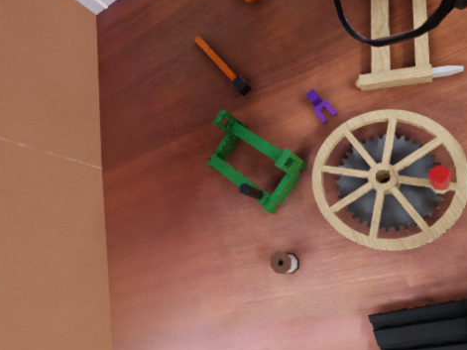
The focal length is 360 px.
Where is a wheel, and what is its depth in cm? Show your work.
Pixel: (401, 158)
Endpoints: (391, 109), (391, 250)
Size in the image = 250 - 109 = 141 px
Actual size ~ 15.1 cm
Depth = focal length * actual size / size in the image = 360 * 15.1 / 141 = 38.6 cm
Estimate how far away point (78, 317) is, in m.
0.531
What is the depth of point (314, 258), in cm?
43.8
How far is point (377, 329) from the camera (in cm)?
36.9
